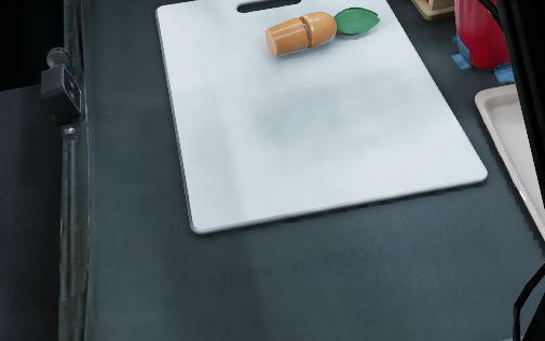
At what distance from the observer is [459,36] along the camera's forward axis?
2.561ft

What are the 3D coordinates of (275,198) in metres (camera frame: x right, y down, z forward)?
(0.002, 0.025, 0.676)

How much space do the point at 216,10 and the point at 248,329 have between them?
437 millimetres

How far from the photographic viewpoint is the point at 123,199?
691 mm

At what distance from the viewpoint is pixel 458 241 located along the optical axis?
646 millimetres

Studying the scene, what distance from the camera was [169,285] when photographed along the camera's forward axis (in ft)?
2.051

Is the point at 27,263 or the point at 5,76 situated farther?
the point at 5,76

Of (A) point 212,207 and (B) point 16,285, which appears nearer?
(A) point 212,207

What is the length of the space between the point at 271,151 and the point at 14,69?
3.251 ft

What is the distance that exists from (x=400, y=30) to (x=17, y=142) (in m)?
0.543

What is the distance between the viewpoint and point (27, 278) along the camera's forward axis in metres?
0.835

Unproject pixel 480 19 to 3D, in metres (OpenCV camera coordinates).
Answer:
(0.207, -0.151, 0.731)

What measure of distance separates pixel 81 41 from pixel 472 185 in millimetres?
487

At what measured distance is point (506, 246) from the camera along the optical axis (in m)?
0.641

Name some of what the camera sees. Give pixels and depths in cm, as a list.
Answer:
- white cutting board [338,153]: 71.0 cm
- orange carrot [351,22]: 81.6 cm

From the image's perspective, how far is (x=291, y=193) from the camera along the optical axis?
0.679 metres

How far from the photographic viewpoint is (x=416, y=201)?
2.219ft
